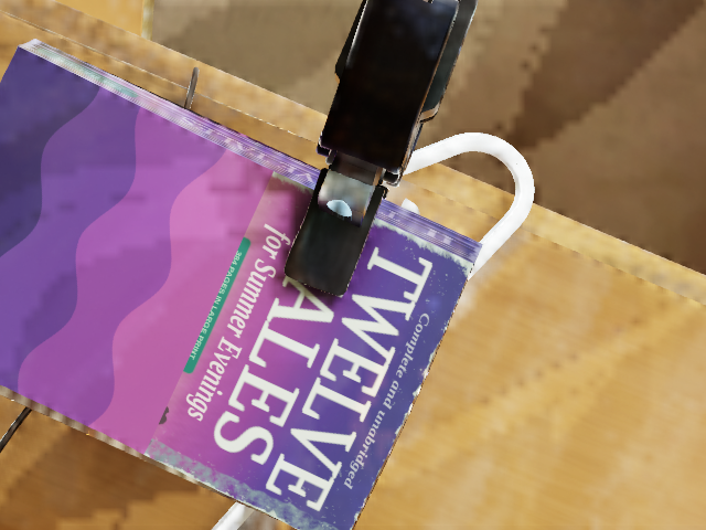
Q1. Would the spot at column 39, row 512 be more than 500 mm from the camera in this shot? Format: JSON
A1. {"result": true}

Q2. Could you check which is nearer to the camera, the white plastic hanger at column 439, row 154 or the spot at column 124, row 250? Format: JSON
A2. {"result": "spot at column 124, row 250"}

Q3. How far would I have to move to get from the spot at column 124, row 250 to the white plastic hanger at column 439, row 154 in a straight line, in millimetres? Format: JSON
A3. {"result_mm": 171}

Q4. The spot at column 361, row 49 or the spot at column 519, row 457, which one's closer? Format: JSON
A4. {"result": "spot at column 361, row 49"}

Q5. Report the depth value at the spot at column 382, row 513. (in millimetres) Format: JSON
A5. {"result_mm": 918}

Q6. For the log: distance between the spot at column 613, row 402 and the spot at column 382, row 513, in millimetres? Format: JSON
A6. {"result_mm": 97}

